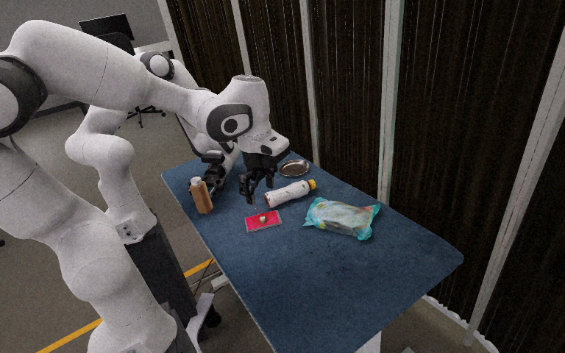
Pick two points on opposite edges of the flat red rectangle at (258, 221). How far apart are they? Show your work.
Physical size ≈ 12.9 cm
Opposite edges: (245, 225), (280, 216)
Size in the image = √((280 − 245)² + (225 − 216)²) = 36 px
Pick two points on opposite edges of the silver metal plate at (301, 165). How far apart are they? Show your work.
Physical size ≈ 13.7 cm
Opposite edges: (279, 168), (309, 168)
Size in the image = 309 − 279 = 30 px
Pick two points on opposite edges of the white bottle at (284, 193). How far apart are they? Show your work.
Physical size ≈ 19.5 cm
Opposite edges: (265, 201), (311, 184)
Size in the image = √((311 − 265)² + (201 − 184)²) = 49 px
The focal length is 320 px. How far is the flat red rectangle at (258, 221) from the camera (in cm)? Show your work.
Depth = focal length × physical size / size in the image = 320 × 12.9 / 36 = 114.7 cm
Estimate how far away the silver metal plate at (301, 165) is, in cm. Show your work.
Depth = focal length × physical size / size in the image = 320 × 13.7 / 30 = 146.1 cm
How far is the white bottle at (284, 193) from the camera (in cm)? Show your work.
Depth = focal length × physical size / size in the image = 320 × 19.5 / 49 = 127.3 cm
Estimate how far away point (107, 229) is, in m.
0.632
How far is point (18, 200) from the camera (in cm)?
49.5
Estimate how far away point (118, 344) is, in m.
0.725
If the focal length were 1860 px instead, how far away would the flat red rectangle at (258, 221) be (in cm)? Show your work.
Depth = focal length × physical size / size in the image = 1860 × 12.9 / 36 = 666.5 cm
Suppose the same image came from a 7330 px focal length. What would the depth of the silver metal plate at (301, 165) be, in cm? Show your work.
Depth = focal length × physical size / size in the image = 7330 × 13.7 / 30 = 3347.4 cm
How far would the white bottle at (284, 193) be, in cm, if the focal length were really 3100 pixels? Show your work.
Depth = focal length × physical size / size in the image = 3100 × 19.5 / 49 = 1233.7 cm
